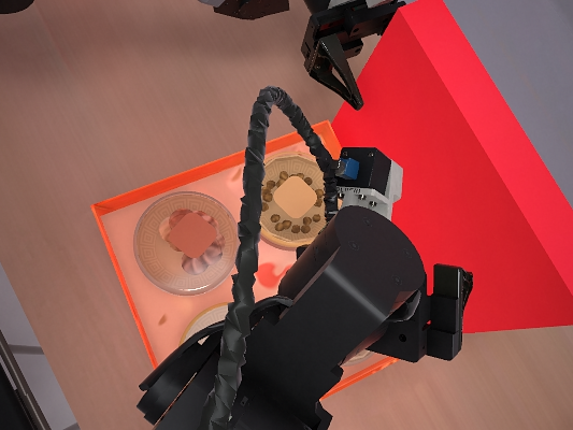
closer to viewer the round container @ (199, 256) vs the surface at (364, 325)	the surface at (364, 325)
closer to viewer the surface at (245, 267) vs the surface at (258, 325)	the surface at (245, 267)
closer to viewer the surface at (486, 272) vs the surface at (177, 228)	the surface at (486, 272)
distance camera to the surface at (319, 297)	253 mm
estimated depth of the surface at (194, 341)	276 mm
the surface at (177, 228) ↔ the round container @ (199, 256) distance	38 mm
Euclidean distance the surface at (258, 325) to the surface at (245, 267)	84 mm
